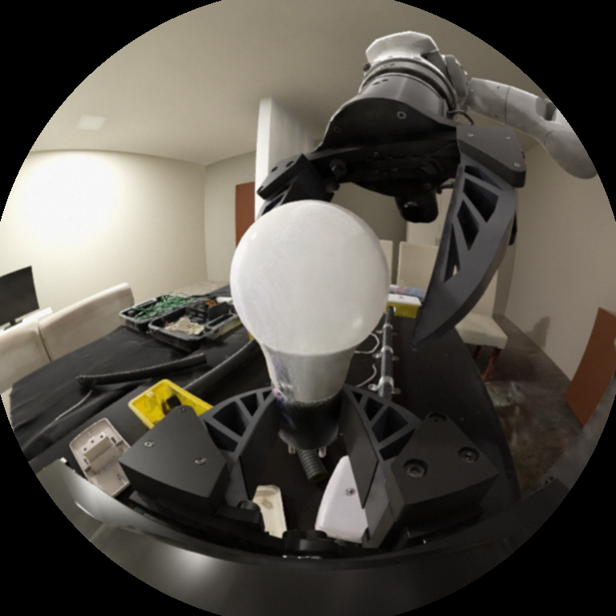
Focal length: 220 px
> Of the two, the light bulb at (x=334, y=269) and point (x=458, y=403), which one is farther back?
point (x=458, y=403)
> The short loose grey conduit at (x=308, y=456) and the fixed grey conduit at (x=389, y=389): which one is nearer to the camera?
short loose grey conduit
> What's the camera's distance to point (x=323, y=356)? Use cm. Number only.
6.8
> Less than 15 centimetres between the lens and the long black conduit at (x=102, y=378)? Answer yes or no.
No.
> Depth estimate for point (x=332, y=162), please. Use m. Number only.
0.110
